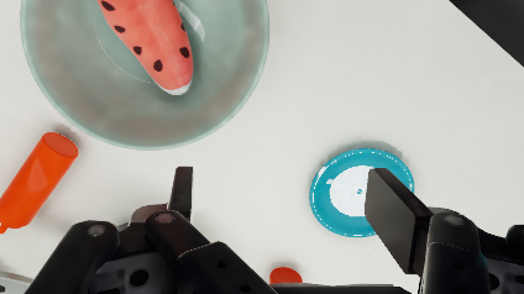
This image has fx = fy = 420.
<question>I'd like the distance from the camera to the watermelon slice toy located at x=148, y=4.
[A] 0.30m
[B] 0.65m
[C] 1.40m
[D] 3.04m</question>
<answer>A</answer>
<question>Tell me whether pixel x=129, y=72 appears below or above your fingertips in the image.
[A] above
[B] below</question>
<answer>A</answer>
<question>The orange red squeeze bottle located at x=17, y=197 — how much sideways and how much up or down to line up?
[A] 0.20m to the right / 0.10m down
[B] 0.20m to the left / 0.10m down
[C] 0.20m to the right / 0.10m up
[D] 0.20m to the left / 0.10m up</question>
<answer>B</answer>
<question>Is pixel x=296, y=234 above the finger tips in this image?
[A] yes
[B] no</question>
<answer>B</answer>
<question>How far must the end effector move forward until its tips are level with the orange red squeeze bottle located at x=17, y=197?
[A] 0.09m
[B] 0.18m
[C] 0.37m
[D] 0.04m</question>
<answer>B</answer>
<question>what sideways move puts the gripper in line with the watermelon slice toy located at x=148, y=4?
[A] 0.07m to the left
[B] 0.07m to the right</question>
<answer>A</answer>
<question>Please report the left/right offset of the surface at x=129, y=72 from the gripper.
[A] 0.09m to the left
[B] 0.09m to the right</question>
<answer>A</answer>
